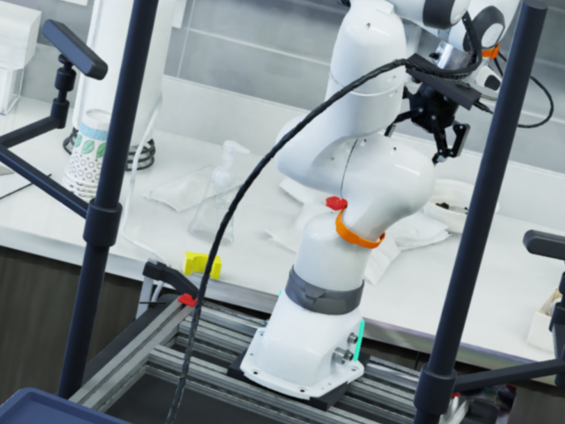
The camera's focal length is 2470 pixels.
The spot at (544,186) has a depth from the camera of 4.64 m.
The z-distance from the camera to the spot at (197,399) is 3.82 m.
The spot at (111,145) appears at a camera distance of 3.54 m.
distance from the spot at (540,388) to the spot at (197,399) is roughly 0.66 m
